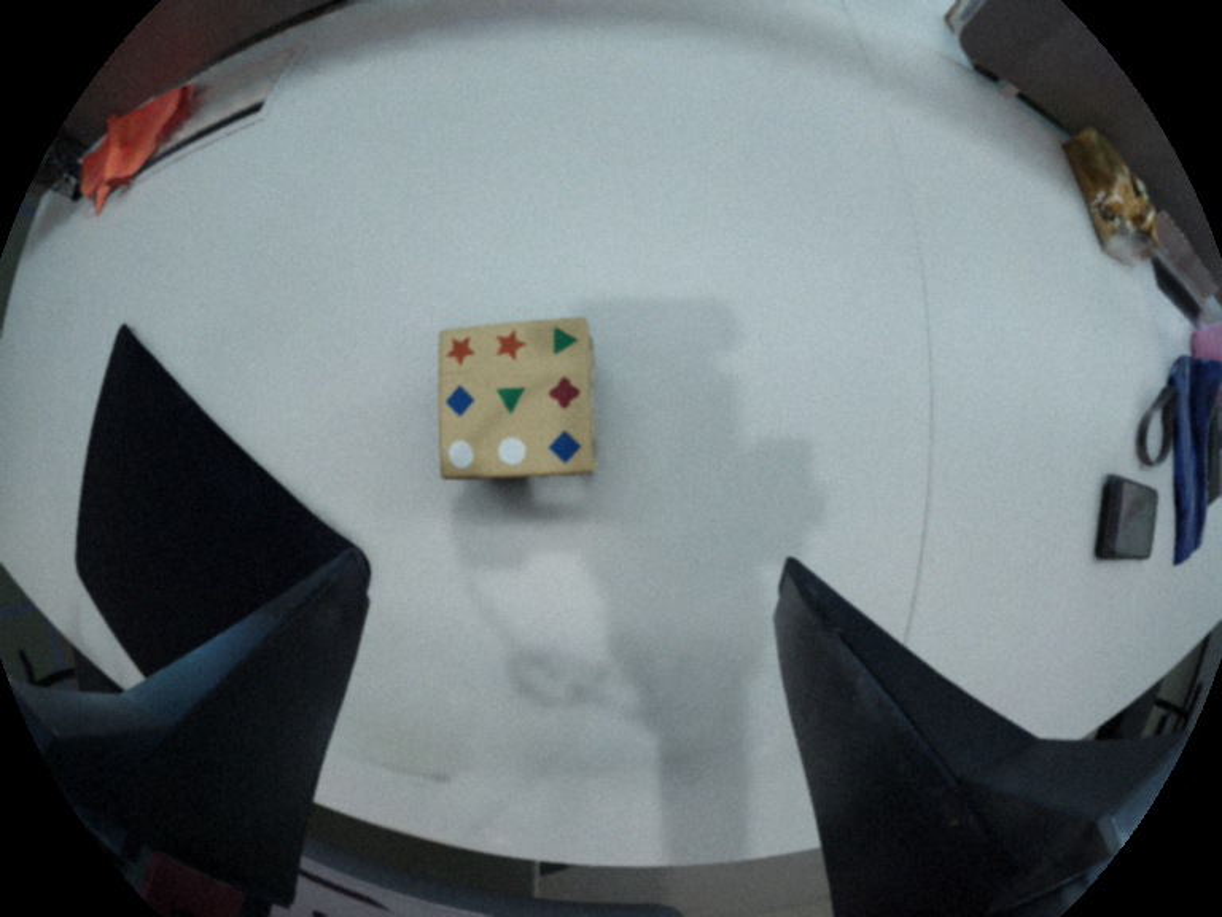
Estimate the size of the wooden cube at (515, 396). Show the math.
True span ≈ 5.8 cm
Opposite edges: (513, 321), (519, 478)
Apparent span = √((519 - 513)² + (478 - 321)²) = 157 px
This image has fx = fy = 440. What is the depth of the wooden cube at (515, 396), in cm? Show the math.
Depth = focal length · true span / apparent span = 440 · 5.8 / 157 = 16.3 cm
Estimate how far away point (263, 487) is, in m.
0.208
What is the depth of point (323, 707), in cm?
6.3
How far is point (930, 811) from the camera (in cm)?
3.1
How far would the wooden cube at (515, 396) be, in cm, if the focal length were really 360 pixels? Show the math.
Depth = focal length · true span / apparent span = 360 · 5.8 / 157 = 13.3 cm
